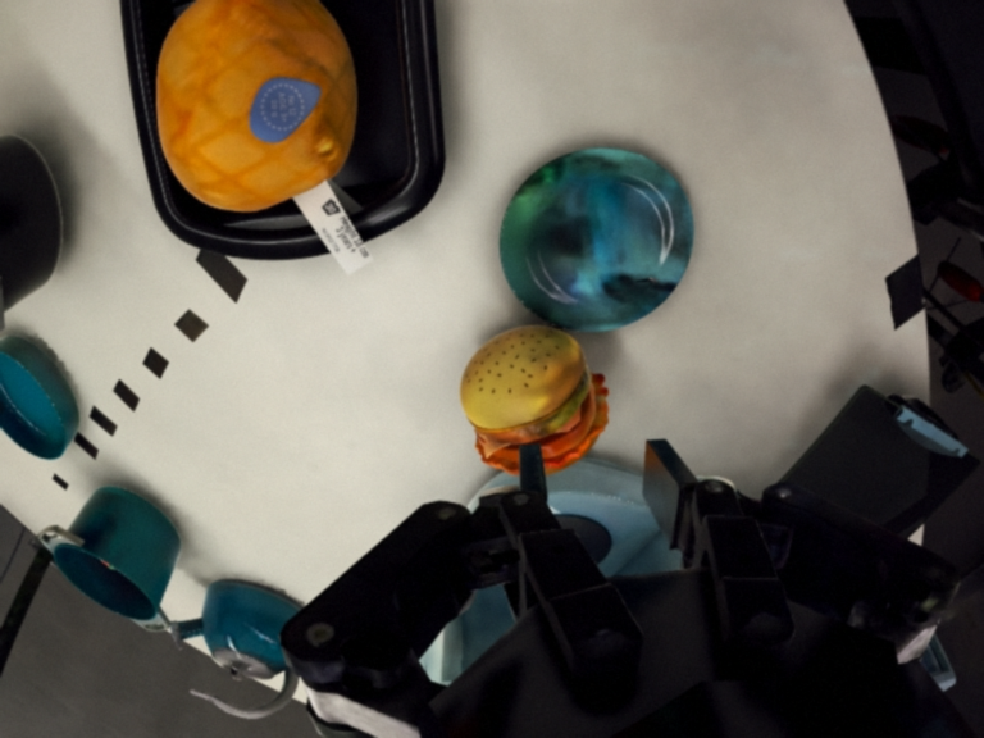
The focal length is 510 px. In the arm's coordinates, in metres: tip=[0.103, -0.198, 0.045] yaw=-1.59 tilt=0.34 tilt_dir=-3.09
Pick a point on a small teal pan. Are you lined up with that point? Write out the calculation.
Small teal pan: pixel (44, 395)
Spot straight below the gripper: (552, 306)
Offset right in the image ≈ -0.411 m
Offset up in the image ≈ -0.051 m
Image right, in the arm's axes = (cos(yaw), sin(yaw)) = (cos(-1.59), sin(-1.59)) = (-0.019, -1.000)
Image up, in the arm's axes = (-sin(yaw), cos(yaw)) = (1.000, -0.019)
Move = offset right · image right + offset up · image up = -0.411 · (-0.019, -1.000) + (-0.051) · (1.000, -0.019) = (-0.043, 0.412) m
Goal = tip + move = (0.103, -0.198) + (-0.043, 0.412) = (0.060, 0.214) m
Distance to move = √((-0.043)² + 0.412²) = 0.414 m
Lined up (within 0.02 m)? 0.414 ≥ 0.02, so no
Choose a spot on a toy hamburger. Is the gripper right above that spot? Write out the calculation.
Toy hamburger: pixel (514, 373)
Spot straight below the gripper: (552, 306)
Offset right in the image ≈ -0.023 m
Offset up in the image ≈ -0.012 m
Image right, in the arm's axes = (cos(yaw), sin(yaw)) = (cos(-1.59), sin(-1.59)) = (-0.019, -1.000)
Image up, in the arm's axes = (-sin(yaw), cos(yaw)) = (1.000, -0.019)
Move = offset right · image right + offset up · image up = -0.023 · (-0.019, -1.000) + (-0.012) · (1.000, -0.019) = (-0.012, 0.023) m
Goal = tip + move = (0.103, -0.198) + (-0.012, 0.023) = (0.091, -0.175) m
Distance to move = √((-0.012)² + 0.023²) = 0.026 m
Lined up (within 0.02 m)? 0.026 ≥ 0.02, so no
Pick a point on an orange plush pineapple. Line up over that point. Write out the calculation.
Orange plush pineapple: pixel (224, 141)
Spot straight below the gripper: (552, 306)
Offset right in the image ≈ -0.122 m
Offset up in the image ≈ 0.111 m
Image right, in the arm's axes = (cos(yaw), sin(yaw)) = (cos(-1.59), sin(-1.59)) = (-0.019, -1.000)
Image up, in the arm's axes = (-sin(yaw), cos(yaw)) = (1.000, -0.019)
Move = offset right · image right + offset up · image up = -0.122 · (-0.019, -1.000) + 0.111 · (1.000, -0.019) = (0.113, 0.120) m
Goal = tip + move = (0.103, -0.198) + (0.113, 0.120) = (0.216, -0.078) m
Distance to move = √(0.113² + 0.120²) = 0.165 m
Already lined up (within 0.02 m)? 0.165 ≥ 0.02, so no
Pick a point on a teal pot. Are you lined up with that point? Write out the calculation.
Teal pot: pixel (123, 532)
Spot straight below the gripper: (552, 306)
Offset right in the image ≈ -0.351 m
Offset up in the image ≈ -0.164 m
Image right, in the arm's axes = (cos(yaw), sin(yaw)) = (cos(-1.59), sin(-1.59)) = (-0.019, -1.000)
Image up, in the arm's axes = (-sin(yaw), cos(yaw)) = (1.000, -0.019)
Move = offset right · image right + offset up · image up = -0.351 · (-0.019, -1.000) + (-0.164) · (1.000, -0.019) = (-0.157, 0.354) m
Goal = tip + move = (0.103, -0.198) + (-0.157, 0.354) = (-0.054, 0.156) m
Distance to move = √((-0.157)² + 0.354²) = 0.387 m
Lined up (within 0.02 m)? 0.387 ≥ 0.02, so no
